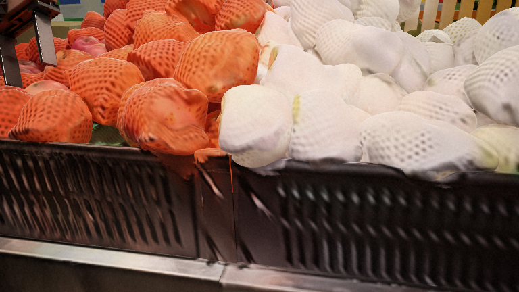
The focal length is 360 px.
Prompt: From the netted apple near (160, 114), how far is the netted fruit near (428, 149)?
Response: about 0.274 m

Prompt: For a two-finger grasp, how wide is the netted apple near (160, 114)?
Response: about 0.098 m

Prompt: I'd like the distance from the camera to the netted fruit near (428, 149).
Response: about 0.355 m

